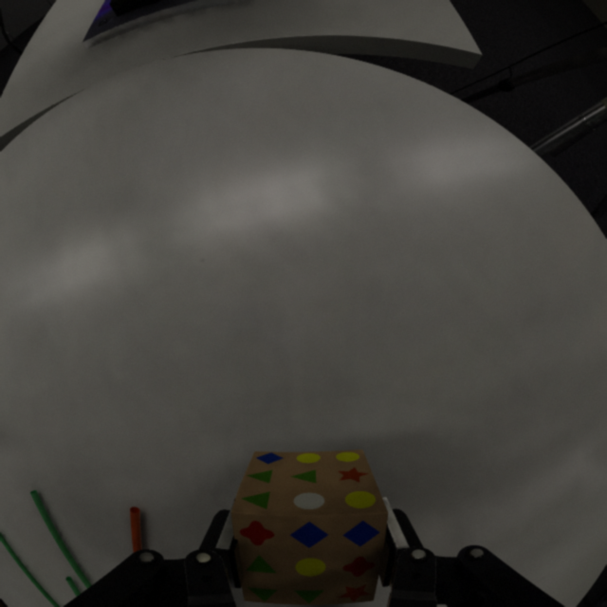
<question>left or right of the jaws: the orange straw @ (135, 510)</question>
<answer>Left.</answer>
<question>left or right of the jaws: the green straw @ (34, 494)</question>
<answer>Left.</answer>
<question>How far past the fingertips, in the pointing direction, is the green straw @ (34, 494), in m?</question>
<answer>About 0.058 m.</answer>
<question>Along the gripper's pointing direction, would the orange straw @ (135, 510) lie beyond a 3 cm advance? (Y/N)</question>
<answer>Y.</answer>
